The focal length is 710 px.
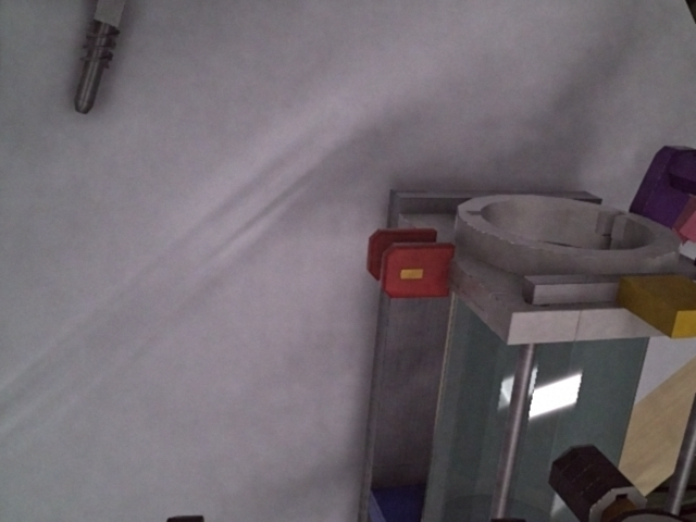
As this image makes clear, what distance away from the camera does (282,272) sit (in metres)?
0.357

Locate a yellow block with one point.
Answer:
(675,290)

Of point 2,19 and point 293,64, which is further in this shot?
point 293,64

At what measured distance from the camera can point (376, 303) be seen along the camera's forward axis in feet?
1.237

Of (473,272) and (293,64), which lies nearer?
(473,272)

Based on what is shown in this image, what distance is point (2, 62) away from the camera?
0.957ft

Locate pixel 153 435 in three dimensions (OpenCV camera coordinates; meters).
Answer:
(-0.101, 0.091, 0.370)

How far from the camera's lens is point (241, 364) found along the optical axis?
0.369m

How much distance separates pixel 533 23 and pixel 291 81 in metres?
0.122

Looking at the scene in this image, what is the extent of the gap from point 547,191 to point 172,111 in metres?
0.195

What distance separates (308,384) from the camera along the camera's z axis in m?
0.383

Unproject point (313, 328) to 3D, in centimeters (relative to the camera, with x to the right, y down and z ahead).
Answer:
(-1.8, 3.6, 37.3)

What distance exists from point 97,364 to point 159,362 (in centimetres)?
2.9

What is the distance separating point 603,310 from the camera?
0.246 m

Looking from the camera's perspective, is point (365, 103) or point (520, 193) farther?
point (520, 193)

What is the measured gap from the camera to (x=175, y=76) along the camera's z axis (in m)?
0.311

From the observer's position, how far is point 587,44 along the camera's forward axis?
1.171ft

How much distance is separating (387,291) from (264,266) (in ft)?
0.300
